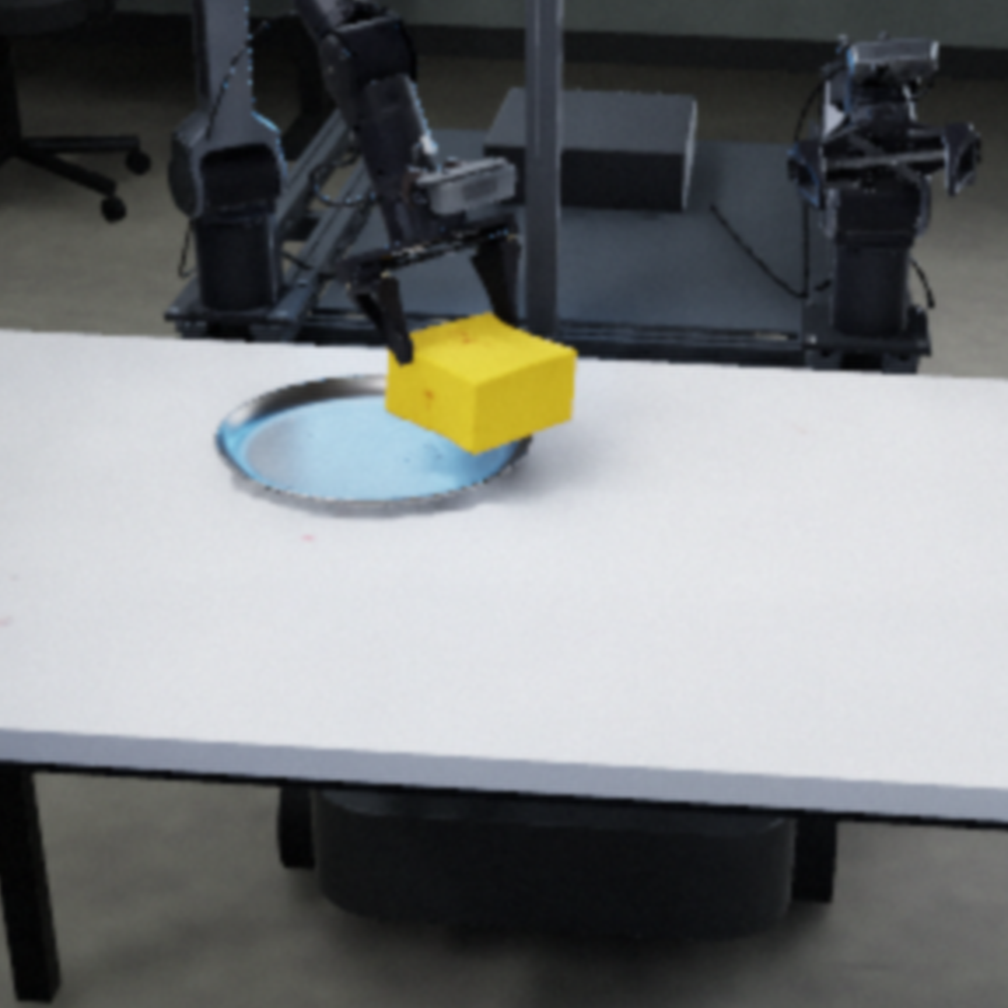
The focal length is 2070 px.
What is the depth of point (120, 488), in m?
1.67
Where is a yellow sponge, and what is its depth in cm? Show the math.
Location: (467, 383)
Endpoints: (413, 354), (566, 420)
Apparent span = √((566 − 413)² + (420 − 354)²) = 167 px
True span ≈ 13.4 cm
Distance = focal length × true span / apparent span = 2070 × 13.4 / 167 = 166.1 cm
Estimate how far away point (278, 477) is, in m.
1.69
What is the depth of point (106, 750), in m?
1.35
